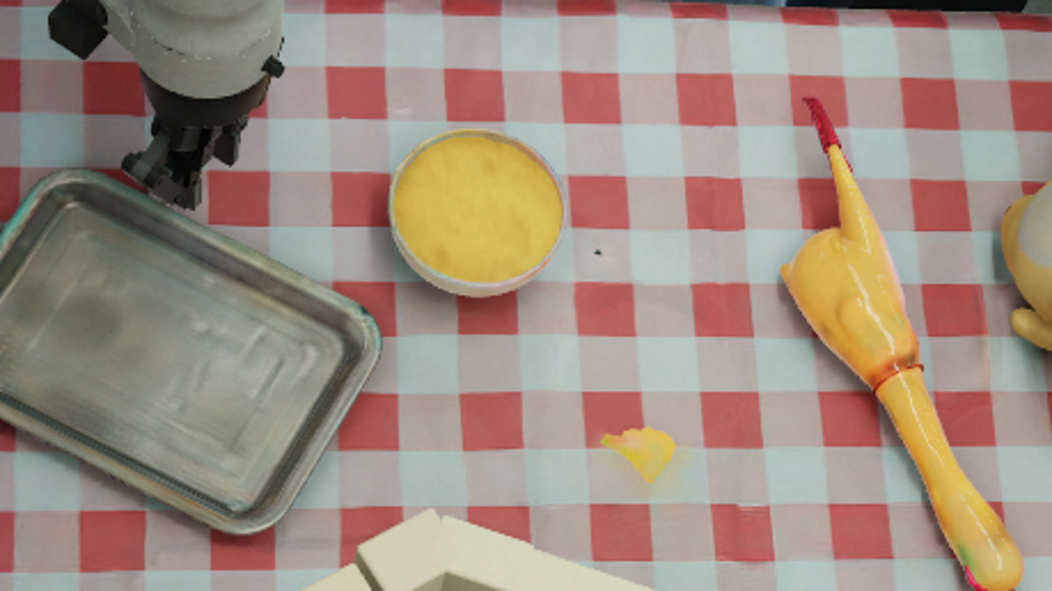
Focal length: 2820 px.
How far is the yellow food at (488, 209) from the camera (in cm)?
184.1
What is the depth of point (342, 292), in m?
1.849
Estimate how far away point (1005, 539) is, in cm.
182.3
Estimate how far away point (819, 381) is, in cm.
188.5
